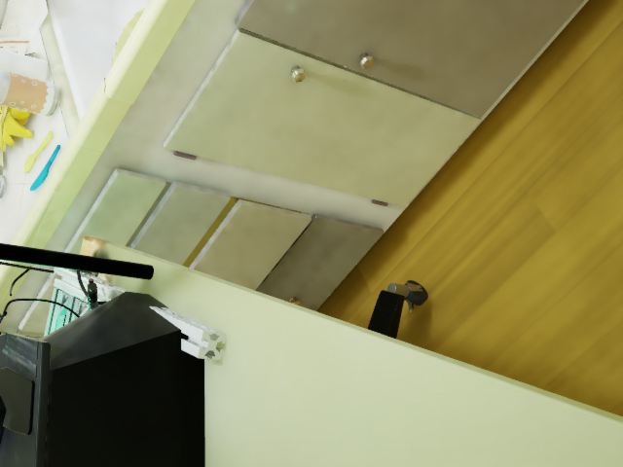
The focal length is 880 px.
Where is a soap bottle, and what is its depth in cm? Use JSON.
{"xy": [26, 87], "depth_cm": 169.4}
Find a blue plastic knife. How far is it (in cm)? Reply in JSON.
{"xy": [46, 169], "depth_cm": 172.1}
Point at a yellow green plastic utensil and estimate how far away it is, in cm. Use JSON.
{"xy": [31, 157], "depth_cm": 179.0}
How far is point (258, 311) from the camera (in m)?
1.176
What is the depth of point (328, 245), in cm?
210.7
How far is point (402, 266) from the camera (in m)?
2.229
